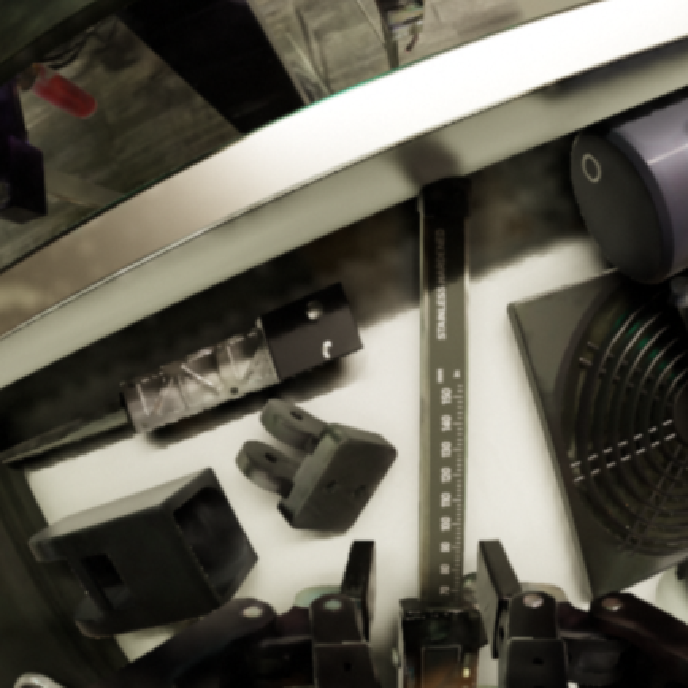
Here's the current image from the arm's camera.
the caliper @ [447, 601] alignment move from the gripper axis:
right 1 centimeter, down 3 centimeters
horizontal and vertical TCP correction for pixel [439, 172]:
right 0 centimeters, up 13 centimeters
